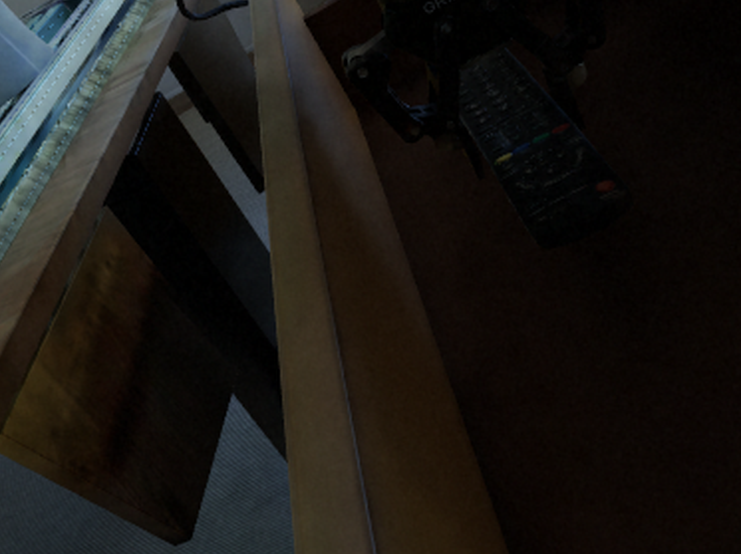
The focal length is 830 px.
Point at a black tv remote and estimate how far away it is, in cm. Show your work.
Position in the image: (573, 175)
Endpoints: (495, 175), (573, 123)
Span in pixels = √((573 - 495)² + (175 - 123)²) = 94 px
True span ≈ 5.0 cm
Depth = focal length · true span / span in pixels = 830 · 5.0 / 94 = 44.1 cm
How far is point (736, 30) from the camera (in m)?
0.588
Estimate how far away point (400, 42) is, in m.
0.437
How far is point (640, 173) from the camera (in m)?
0.521
